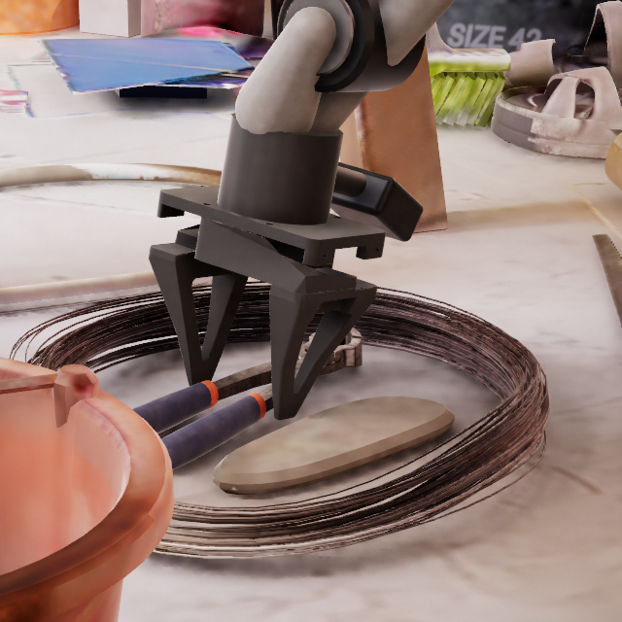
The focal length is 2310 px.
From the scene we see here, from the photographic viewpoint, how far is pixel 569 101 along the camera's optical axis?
1686 millimetres

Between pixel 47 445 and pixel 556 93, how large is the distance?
3.150 feet

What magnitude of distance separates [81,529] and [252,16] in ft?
4.16

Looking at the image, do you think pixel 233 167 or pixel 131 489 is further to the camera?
pixel 233 167

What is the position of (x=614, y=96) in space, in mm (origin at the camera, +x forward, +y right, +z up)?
(1671, 219, 155)

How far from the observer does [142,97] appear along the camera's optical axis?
1.86m

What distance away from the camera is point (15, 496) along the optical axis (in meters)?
0.82

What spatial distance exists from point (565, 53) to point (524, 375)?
793mm

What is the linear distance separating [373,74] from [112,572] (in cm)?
48.4

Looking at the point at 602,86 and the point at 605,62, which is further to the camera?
the point at 605,62

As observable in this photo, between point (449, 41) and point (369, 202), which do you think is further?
point (449, 41)

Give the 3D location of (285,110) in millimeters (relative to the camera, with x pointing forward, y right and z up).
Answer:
(1121, -12, 97)

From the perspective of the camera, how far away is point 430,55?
5.726 feet

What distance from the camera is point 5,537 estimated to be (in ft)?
2.70

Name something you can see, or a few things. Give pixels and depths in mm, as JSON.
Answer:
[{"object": "brown sandal", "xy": [575, 110], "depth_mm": 1754}, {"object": "flat elongated oval slab", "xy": [297, 466], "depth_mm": 1106}, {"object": "bent cream pipe", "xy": [110, 172], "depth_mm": 1624}]

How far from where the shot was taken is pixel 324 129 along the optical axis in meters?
1.15

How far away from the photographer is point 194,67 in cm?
184.6

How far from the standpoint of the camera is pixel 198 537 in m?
1.02
